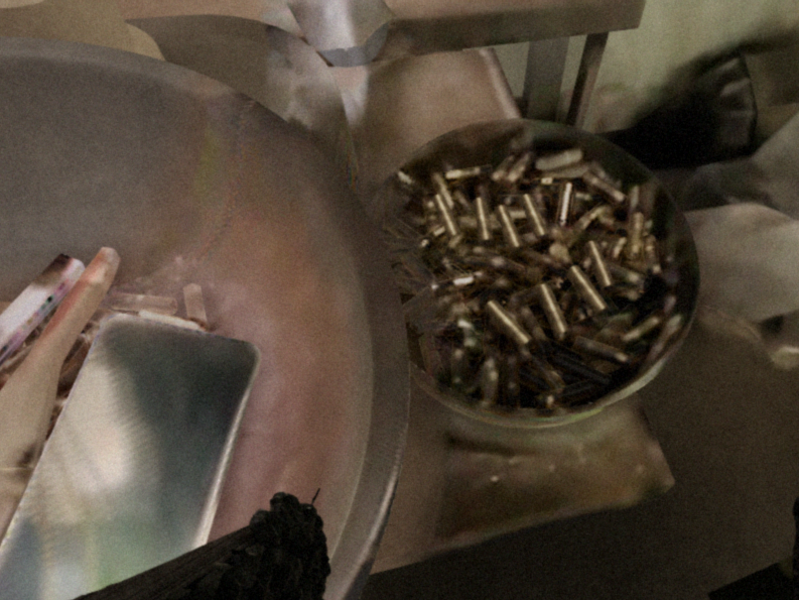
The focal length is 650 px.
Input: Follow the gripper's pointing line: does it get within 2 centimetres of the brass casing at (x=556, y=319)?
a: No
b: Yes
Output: a
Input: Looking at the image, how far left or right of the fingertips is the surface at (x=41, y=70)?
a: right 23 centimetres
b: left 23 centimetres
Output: b
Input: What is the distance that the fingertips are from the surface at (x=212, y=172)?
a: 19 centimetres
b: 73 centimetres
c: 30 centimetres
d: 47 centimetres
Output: c
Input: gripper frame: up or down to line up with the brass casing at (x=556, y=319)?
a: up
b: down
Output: b
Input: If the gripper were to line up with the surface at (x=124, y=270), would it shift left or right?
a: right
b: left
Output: b
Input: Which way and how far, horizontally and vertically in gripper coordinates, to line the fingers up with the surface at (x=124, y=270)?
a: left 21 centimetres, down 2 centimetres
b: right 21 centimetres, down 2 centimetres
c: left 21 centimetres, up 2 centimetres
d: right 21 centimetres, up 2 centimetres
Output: a
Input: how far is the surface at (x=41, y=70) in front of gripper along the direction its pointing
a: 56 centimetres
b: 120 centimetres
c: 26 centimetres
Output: c
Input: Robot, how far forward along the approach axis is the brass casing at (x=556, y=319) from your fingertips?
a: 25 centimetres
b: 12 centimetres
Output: a
